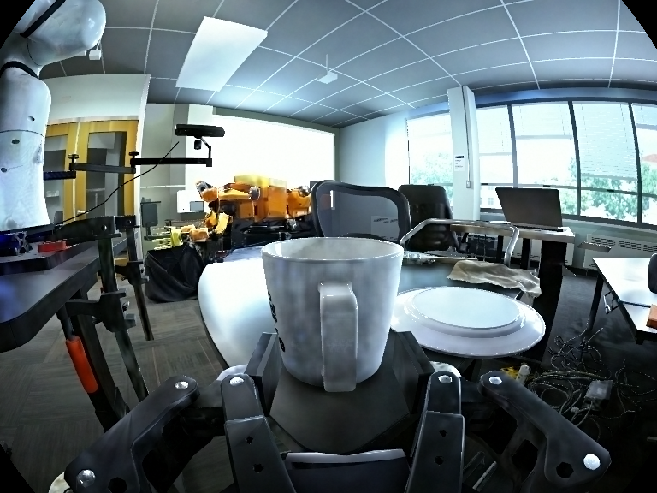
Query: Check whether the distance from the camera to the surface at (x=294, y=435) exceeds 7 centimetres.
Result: yep
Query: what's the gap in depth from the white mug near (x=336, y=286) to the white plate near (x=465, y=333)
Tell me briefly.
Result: Around 7.6 centimetres, I think.
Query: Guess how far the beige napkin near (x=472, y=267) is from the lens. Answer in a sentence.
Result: I'd say 41.7 centimetres.
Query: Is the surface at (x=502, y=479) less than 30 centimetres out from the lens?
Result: nope
